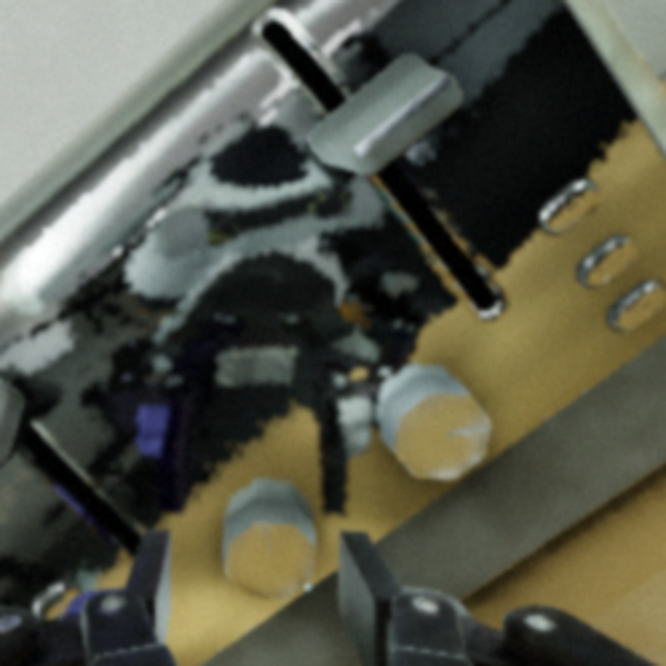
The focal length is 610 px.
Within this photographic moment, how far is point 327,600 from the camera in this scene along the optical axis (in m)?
0.190

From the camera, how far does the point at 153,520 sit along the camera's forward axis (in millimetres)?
172

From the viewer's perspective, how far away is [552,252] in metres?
0.173

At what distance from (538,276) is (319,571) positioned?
0.105m

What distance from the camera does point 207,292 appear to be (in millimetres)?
158

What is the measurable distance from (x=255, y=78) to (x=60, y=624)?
0.433ft

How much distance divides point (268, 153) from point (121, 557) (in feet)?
0.404

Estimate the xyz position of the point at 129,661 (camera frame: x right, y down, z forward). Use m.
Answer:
(-0.031, 0.049, 0.087)

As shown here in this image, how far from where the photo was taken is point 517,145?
6.46 inches

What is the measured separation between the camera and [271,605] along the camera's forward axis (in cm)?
18.7

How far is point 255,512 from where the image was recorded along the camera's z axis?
0.170 m

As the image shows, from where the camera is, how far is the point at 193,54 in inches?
6.29

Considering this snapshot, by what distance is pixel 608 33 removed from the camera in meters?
0.161

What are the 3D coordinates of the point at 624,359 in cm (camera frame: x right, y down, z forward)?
(7.6, 0.7, 18.6)

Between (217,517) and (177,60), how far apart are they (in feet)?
0.429

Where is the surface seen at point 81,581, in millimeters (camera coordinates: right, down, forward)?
(-77, 74, 174)

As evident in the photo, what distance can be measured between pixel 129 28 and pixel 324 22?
1.031 ft
